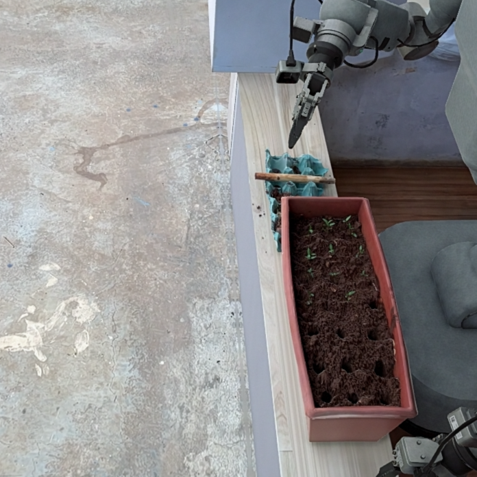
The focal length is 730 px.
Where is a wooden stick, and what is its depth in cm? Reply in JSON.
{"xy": [280, 178], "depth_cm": 171.8}
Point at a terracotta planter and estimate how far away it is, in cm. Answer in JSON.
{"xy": [358, 419], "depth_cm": 123.4}
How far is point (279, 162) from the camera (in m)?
1.784
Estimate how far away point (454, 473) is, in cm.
95.7
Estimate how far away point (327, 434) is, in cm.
129.3
